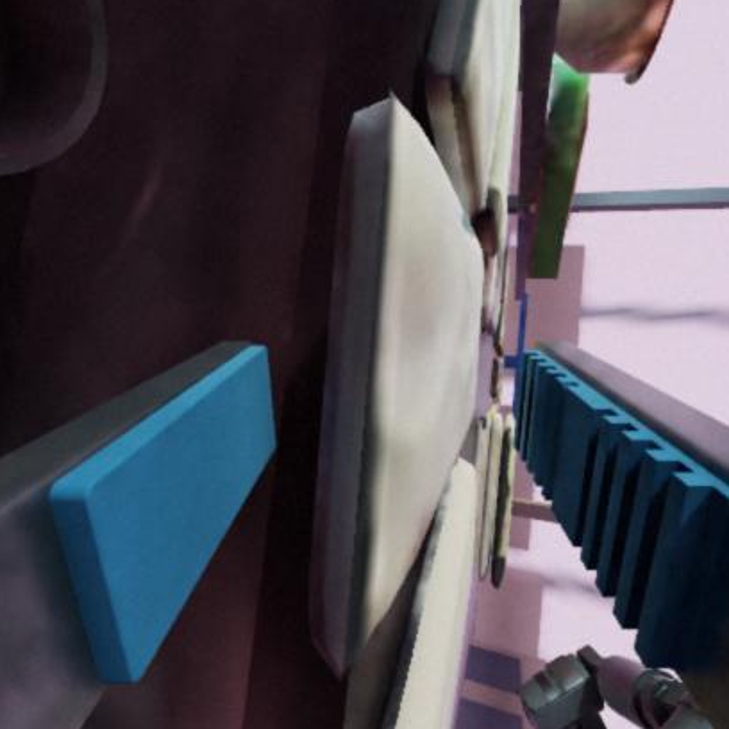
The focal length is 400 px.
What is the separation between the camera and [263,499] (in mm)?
141

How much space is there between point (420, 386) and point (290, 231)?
96 mm

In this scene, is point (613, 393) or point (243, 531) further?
point (243, 531)

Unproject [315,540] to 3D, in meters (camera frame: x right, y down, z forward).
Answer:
(-0.008, 0.032, 0.073)

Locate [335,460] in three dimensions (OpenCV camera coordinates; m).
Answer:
(-0.004, 0.017, 0.071)

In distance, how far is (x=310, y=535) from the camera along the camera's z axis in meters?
0.115

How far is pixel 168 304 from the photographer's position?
166 millimetres

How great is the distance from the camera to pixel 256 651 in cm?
11.7

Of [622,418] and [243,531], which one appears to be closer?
[622,418]

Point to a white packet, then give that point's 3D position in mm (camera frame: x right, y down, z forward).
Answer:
(386, 258), at (5, -18, 67)

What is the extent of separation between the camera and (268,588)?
0.118 meters

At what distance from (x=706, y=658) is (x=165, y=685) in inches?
6.90

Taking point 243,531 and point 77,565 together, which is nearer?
point 77,565

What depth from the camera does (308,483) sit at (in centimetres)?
11.6

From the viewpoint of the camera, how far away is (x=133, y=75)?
187 mm

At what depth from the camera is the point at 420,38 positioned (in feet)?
0.395

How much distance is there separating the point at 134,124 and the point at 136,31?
0.045 meters

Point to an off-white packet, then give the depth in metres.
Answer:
[492, 470], 0.422 metres

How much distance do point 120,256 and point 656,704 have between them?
57.7 cm
